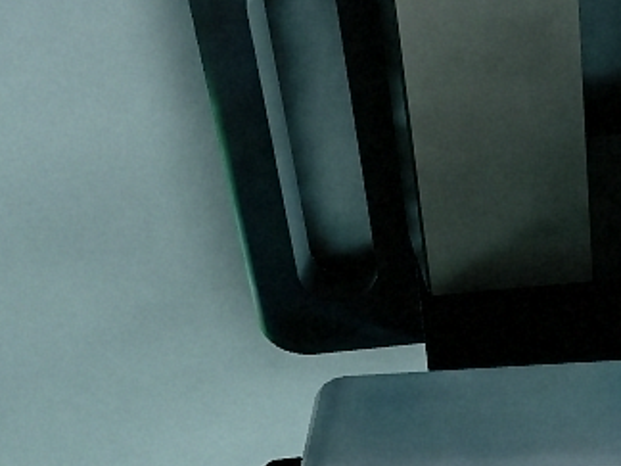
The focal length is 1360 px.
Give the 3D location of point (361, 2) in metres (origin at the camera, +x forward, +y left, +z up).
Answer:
(0.193, -0.007, 0.033)

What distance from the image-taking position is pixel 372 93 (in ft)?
0.66

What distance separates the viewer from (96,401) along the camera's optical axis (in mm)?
251

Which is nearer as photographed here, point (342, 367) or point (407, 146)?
point (407, 146)

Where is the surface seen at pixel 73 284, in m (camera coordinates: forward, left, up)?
(0.236, 0.040, -0.009)

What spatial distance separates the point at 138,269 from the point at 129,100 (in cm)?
3.3

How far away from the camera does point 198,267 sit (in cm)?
23.3

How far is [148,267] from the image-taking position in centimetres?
23.3

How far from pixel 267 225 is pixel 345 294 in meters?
0.02

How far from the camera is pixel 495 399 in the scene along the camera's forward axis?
0.14 m

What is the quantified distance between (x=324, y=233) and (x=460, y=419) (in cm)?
9.4

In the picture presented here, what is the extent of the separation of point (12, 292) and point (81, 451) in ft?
0.12

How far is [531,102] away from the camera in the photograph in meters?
0.18

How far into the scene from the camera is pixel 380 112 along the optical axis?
203 millimetres

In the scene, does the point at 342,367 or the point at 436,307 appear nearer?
the point at 436,307

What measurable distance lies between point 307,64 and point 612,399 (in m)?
0.09

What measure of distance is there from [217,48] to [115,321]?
0.06m

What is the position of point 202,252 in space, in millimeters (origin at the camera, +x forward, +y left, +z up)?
(231, 18, -3)

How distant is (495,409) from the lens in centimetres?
13.6

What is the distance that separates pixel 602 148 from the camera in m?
0.19
